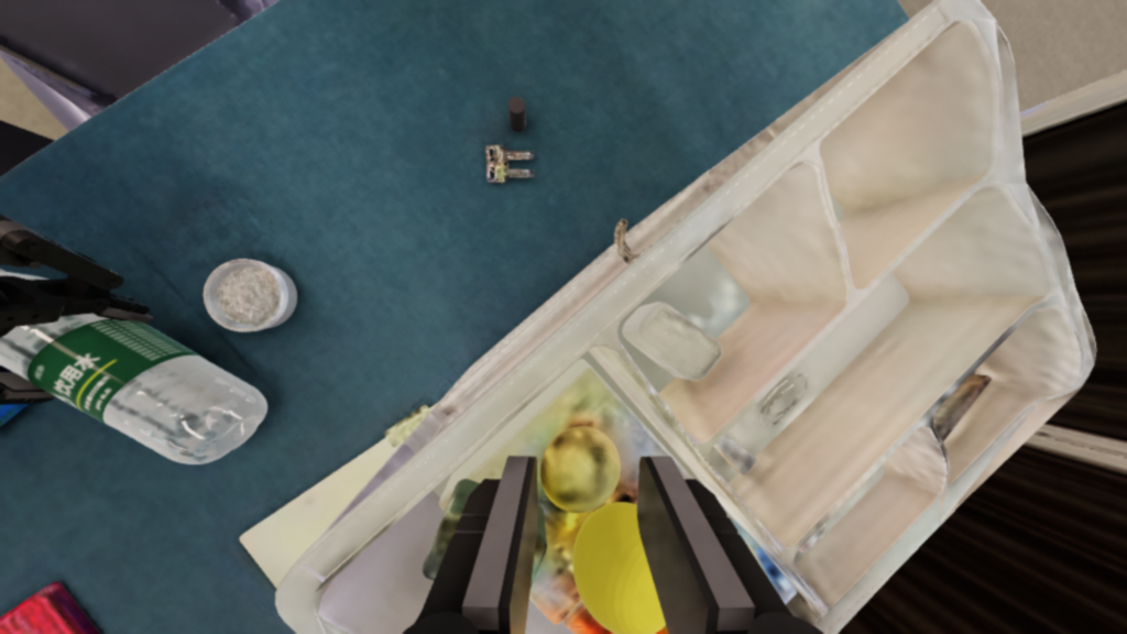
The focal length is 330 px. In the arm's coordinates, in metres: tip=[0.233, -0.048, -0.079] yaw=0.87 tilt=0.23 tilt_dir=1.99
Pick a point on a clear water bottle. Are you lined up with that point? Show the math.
Clear water bottle: at (86, 367)
Spot straight below the gripper: (583, 486)
Offset right in the picture ≈ -0.307 m
Offset up in the picture ≈ 0.012 m
Picture right, in the arm's axes = (cos(yaw), sin(yaw)) = (cos(0.87), sin(0.87)) = (0.645, 0.764)
Picture up, in the arm's axes = (-sin(yaw), cos(yaw)) = (-0.764, 0.645)
Move = offset right * picture right + offset up * picture up = -0.307 * (0.645, 0.764) + 0.012 * (-0.764, 0.645) = (-0.207, -0.227) m
Target = tip + move = (0.233, -0.048) + (-0.207, -0.227) = (0.026, -0.275) m
Distance to move = sqrt((-0.207)^2 + (-0.227)^2) = 0.307 m
Lined up (within 0.02 m)? 0.307 >= 0.02, so no
